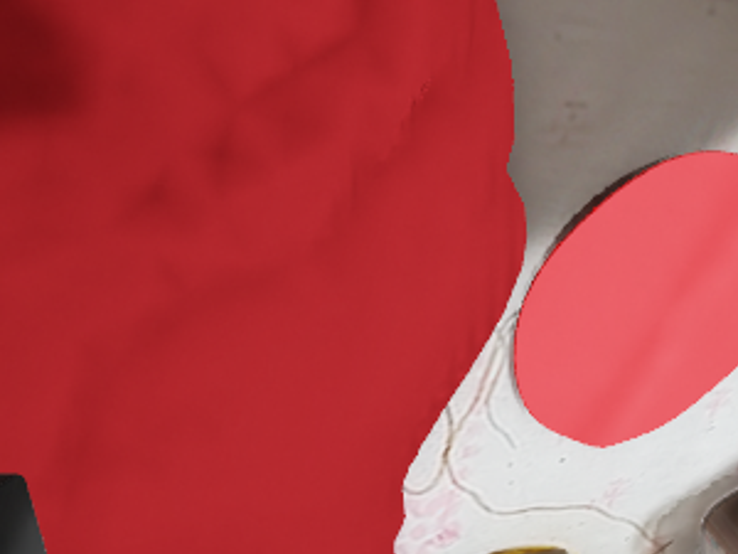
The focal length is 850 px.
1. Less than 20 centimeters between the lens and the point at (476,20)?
Yes
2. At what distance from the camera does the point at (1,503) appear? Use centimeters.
9.2 centimeters
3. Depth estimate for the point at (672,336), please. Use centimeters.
25.1 centimeters
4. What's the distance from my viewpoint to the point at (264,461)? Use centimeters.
19.8 centimeters
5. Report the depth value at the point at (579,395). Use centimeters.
25.4 centimeters
